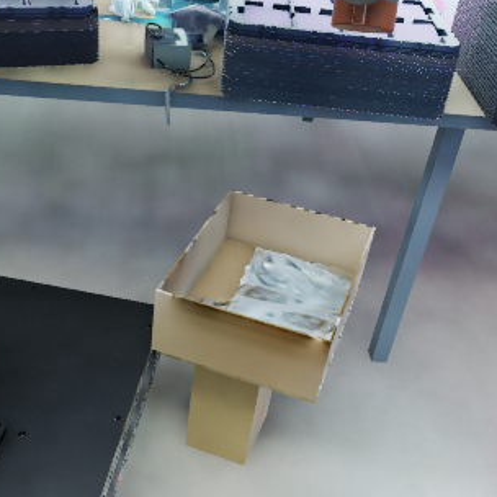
Input: Edge to edge, how wide is the open cardboard box at (201, 324), in cm?
Output: 31.0 cm.
